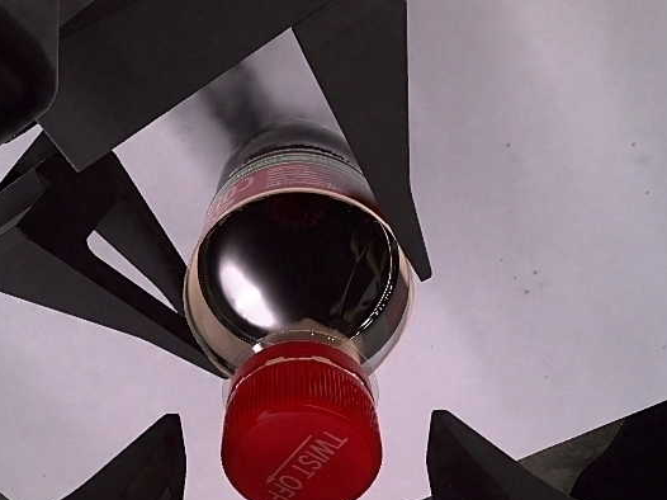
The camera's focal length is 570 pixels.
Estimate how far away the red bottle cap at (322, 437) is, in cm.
10.1
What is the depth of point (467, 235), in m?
0.253
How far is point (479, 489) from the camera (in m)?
0.085
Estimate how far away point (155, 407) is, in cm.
30.6
